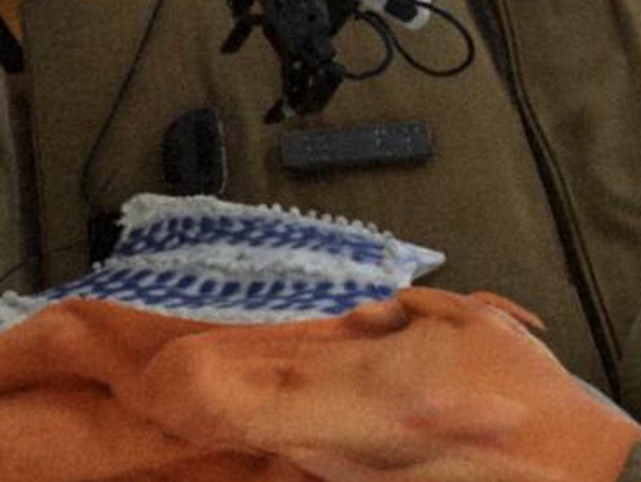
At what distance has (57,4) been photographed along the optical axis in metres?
0.950

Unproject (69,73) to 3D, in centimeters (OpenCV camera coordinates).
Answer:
(-31.2, -20.8, 93.0)

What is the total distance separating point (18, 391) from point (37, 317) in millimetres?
49

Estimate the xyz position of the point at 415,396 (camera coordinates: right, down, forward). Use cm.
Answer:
(4.8, 7.9, 40.8)

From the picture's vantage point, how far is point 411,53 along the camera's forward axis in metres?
0.953

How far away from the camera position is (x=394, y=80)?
37.17 inches

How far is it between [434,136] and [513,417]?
55.5cm

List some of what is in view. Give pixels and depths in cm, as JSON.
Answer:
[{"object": "black remote control", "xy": [325, 150], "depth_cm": 89.5}]

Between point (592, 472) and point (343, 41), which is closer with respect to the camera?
point (592, 472)

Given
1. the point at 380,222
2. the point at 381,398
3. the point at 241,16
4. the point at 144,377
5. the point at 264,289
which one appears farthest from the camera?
the point at 380,222

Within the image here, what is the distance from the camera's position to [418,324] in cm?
42.6

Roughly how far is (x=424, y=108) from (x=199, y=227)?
0.333m

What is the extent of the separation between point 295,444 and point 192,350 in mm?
79

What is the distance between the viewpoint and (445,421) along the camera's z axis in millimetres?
403

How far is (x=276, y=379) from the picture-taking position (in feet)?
1.402

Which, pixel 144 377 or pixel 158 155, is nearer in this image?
pixel 144 377

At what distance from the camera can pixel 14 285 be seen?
2.363 feet

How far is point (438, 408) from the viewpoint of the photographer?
406 millimetres
